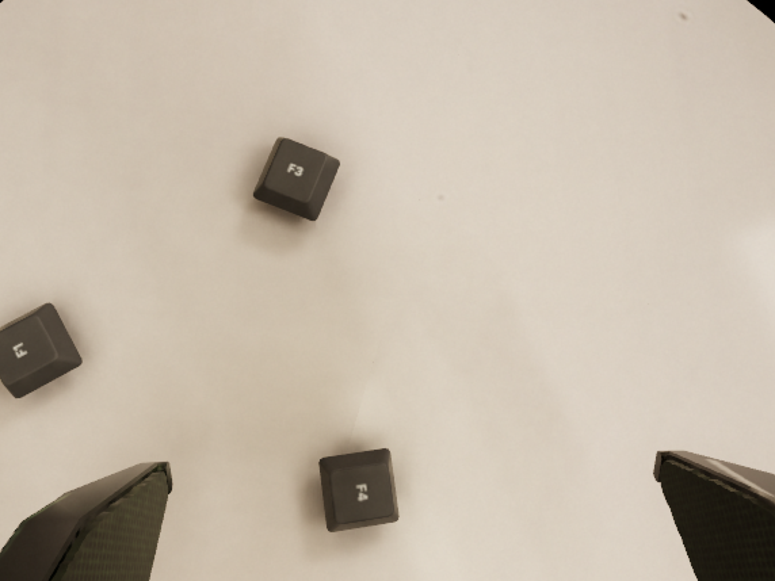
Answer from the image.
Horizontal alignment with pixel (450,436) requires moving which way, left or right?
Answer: right
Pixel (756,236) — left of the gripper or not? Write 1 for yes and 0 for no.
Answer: 0
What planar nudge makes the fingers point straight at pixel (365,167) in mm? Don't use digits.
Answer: left by nine millimetres / up by thirty-eight millimetres
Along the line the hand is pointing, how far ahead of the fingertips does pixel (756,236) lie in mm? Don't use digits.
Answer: eighty-two millimetres
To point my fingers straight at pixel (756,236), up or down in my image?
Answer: up
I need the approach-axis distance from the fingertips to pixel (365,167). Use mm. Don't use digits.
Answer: eighty-seven millimetres
